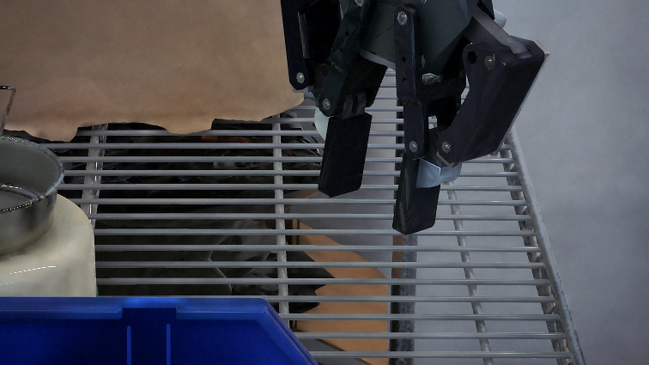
the surface at x=365, y=361 further from lens than the surface at x=63, y=46
(Y/N)
Y

is the surface at x=337, y=51 further away than 2 meters from cam
(Y/N)
N

At what distance from the camera does the surface at x=445, y=45 appear? (Unit: m) Round it.
around 0.9 meters

Any idea how far the surface at x=203, y=288 is from the surface at x=270, y=362? (Unit: m) Round it.
around 0.9 meters

